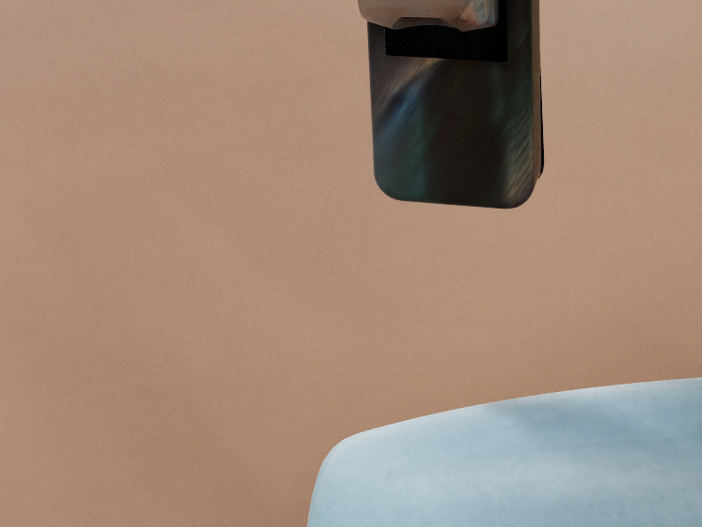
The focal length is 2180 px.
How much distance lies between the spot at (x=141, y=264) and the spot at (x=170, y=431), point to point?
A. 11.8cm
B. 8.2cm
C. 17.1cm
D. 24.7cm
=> B. 8.2cm
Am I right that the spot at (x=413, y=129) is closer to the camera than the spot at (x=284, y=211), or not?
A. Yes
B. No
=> A. Yes
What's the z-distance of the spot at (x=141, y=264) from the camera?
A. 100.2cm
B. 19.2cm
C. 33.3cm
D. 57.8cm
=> D. 57.8cm
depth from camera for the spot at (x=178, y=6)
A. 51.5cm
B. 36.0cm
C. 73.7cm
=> C. 73.7cm
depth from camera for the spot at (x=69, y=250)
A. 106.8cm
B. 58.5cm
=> B. 58.5cm
